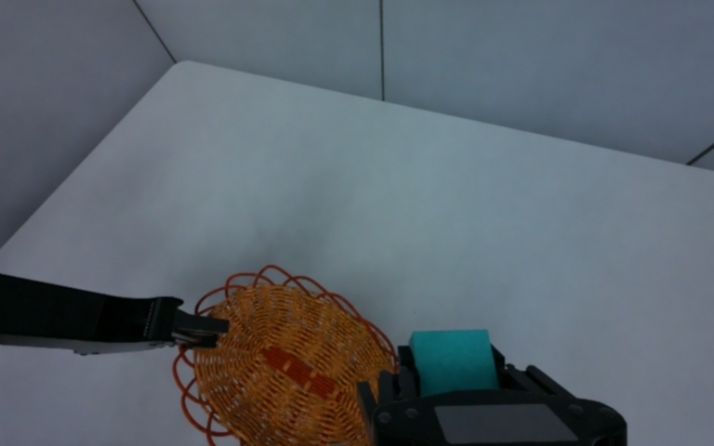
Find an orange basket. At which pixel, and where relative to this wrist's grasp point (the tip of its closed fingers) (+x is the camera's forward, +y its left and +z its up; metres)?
(339, 402), offset (0.060, 0.065, -0.059)

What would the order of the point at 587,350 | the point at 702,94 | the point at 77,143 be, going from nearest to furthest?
1. the point at 587,350
2. the point at 702,94
3. the point at 77,143

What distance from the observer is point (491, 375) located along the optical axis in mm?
156

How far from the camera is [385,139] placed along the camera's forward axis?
1.485 feet

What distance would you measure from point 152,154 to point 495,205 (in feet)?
1.652

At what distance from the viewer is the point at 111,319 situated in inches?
7.49

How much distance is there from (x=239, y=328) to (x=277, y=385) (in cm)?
5.9

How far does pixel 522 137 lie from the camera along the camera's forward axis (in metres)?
0.432

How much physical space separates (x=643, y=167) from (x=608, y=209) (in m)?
0.084

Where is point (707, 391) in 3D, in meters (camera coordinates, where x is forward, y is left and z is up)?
(0.283, -0.318, -0.153)

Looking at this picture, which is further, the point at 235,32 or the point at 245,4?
the point at 235,32

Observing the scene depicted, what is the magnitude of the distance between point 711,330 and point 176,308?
474 mm

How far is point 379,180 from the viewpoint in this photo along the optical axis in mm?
421

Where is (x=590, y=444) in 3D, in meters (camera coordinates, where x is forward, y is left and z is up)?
(0.098, -0.073, -0.069)

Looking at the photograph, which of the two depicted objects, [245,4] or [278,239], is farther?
[245,4]

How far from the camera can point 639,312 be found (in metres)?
0.318

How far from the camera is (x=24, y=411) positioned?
1.082 feet

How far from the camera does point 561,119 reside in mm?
417
